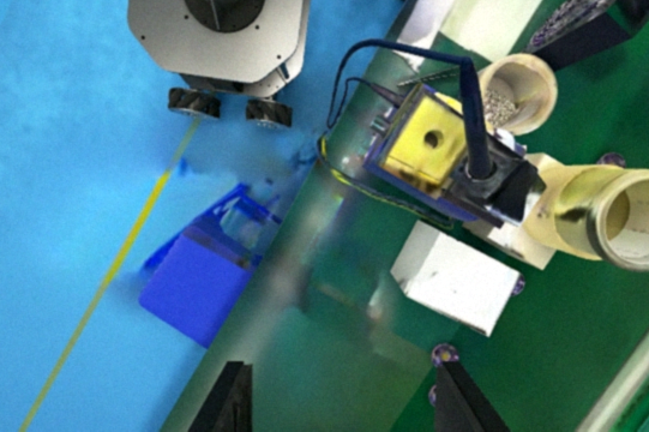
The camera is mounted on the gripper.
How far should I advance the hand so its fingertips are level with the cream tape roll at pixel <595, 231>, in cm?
Close to 12.9 cm.
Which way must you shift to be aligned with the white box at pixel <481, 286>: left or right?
Looks like right.
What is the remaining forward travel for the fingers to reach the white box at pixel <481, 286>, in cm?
Approximately 20.8 cm.
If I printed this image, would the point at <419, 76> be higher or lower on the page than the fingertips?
In the image, the point at <419, 76> appears higher than the fingertips.
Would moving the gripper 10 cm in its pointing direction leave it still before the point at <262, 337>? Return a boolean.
true
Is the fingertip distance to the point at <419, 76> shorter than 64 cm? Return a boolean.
true
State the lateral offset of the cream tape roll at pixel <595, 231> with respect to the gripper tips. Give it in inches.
My estimate is 9.4 in right.
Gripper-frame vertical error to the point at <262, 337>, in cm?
For the arm to point straight at the point at <262, 337>, its up/down shift in the gripper's own frame is 17.9 cm down.
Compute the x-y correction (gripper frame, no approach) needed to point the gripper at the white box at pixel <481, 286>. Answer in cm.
The gripper should go 18.9 cm right and 5.5 cm down.
